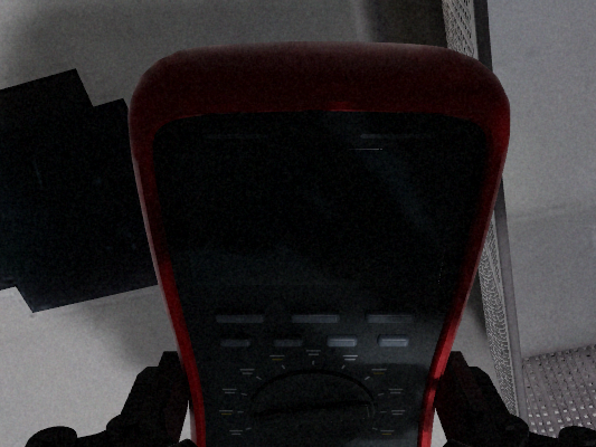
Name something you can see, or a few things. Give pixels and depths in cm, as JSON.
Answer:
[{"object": "red multimeter", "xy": [356, 302], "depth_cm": 17.4}]

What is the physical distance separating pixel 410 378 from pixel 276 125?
3.79 inches

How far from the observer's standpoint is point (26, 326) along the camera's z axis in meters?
0.448

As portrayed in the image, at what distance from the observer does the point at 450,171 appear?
0.148m

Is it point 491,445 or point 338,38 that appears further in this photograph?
point 338,38

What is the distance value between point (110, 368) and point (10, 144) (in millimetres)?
192

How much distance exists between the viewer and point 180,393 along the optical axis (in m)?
0.195

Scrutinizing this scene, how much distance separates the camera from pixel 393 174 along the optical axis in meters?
0.148

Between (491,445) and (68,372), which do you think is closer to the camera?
(491,445)

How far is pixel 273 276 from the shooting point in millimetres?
167

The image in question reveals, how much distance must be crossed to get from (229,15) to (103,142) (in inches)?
4.23

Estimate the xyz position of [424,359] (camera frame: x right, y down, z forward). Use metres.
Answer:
(0.038, 0.041, 0.188)

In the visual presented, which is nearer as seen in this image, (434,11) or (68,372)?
(434,11)

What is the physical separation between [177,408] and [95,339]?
0.952 ft

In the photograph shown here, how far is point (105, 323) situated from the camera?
44.7cm

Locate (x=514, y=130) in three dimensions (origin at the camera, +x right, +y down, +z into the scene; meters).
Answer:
(0.124, -0.053, 0.358)

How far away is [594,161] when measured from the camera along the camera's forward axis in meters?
0.369

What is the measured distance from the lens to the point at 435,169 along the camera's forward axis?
14.7cm
